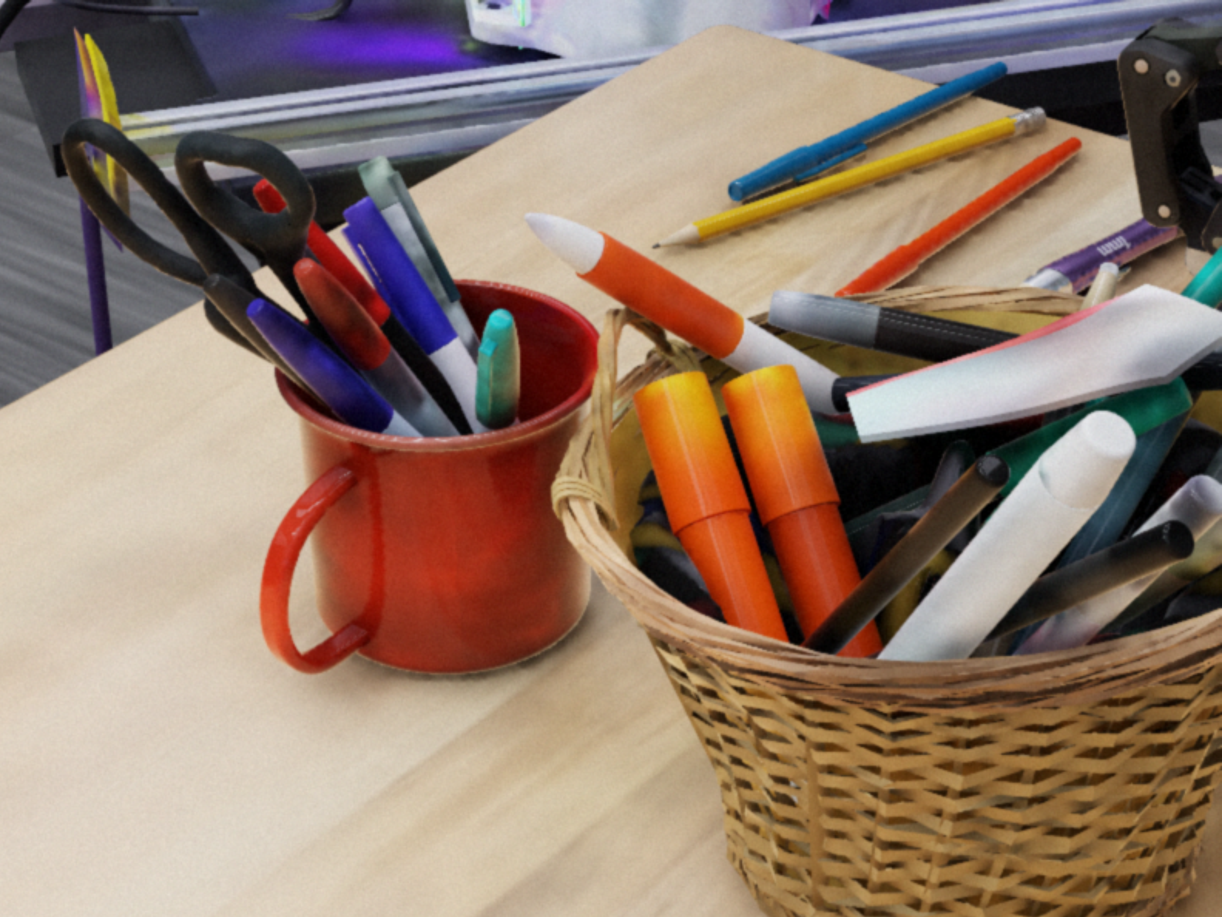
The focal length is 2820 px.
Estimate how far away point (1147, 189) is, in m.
0.867
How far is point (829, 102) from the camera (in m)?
1.088
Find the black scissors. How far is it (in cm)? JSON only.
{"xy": [289, 240], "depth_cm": 72.6}
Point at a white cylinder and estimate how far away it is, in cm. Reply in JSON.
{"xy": [971, 609], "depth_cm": 58.0}
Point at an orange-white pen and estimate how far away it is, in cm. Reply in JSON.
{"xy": [690, 311], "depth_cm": 68.1}
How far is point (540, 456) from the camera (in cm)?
75.6
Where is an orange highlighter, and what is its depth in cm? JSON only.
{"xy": [778, 397], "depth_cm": 66.2}
